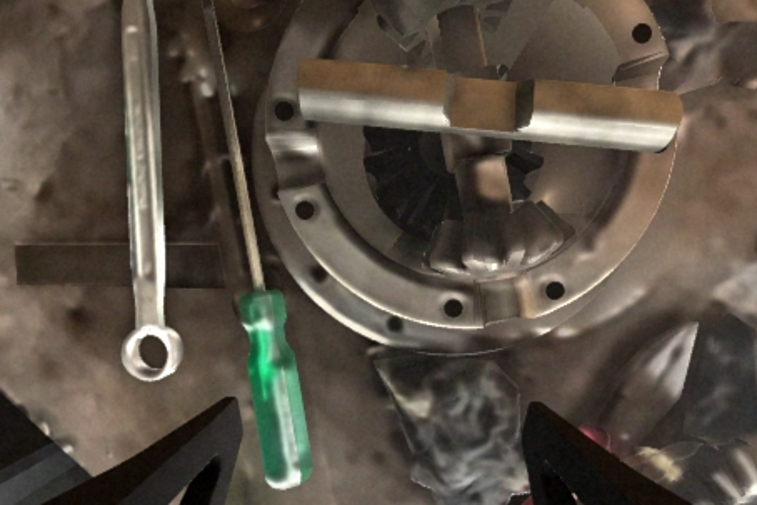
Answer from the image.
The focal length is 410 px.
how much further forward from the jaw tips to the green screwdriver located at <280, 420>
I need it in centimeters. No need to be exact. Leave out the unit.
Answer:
8
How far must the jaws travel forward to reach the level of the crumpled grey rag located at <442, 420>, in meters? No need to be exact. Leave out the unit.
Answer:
0.08
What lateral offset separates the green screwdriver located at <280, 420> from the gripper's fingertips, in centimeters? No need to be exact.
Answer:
left by 6
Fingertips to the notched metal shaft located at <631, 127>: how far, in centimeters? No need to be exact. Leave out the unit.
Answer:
12
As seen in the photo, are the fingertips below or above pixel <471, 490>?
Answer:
above
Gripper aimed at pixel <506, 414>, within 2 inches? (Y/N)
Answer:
N
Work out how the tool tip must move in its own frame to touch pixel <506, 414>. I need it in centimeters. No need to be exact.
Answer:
right by 6, down by 8, forward by 8
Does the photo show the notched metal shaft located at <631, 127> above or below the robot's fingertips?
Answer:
above
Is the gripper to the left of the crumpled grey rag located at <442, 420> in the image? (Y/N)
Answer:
Y
